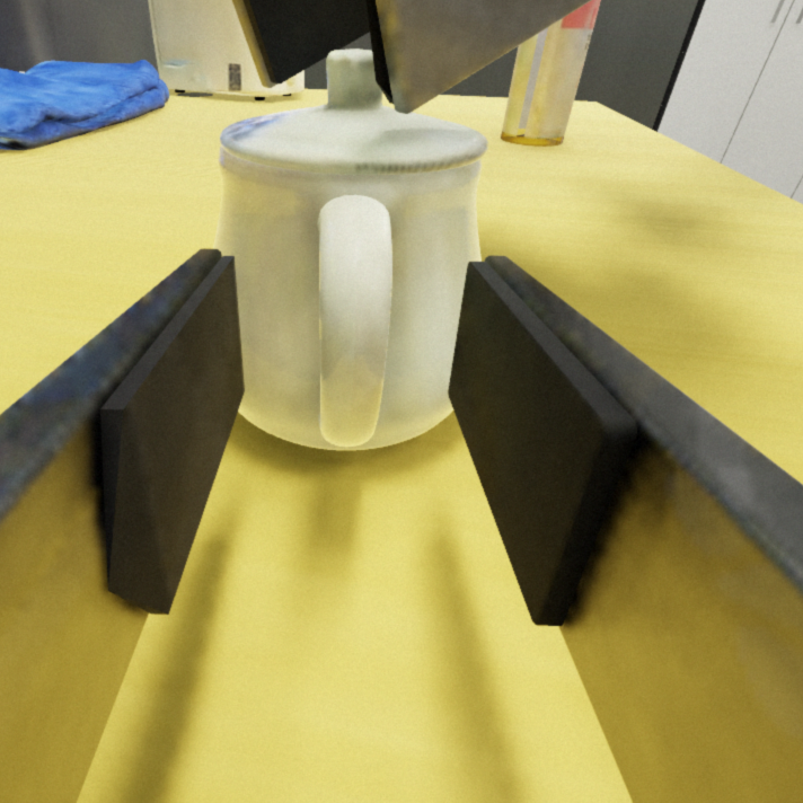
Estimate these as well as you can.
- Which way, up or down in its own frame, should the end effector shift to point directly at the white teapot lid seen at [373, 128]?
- up
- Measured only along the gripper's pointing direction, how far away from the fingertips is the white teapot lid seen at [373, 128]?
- around 1.0 in
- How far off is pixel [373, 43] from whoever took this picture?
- around 3.4 in
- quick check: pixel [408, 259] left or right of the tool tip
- right
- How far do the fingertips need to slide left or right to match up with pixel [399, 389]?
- right: 0.5 in
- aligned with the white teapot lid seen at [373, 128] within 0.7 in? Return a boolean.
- false
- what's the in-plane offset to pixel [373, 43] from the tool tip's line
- right: 0.2 in, up: 1.9 in
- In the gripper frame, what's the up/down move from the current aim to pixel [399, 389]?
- down: 0.7 in
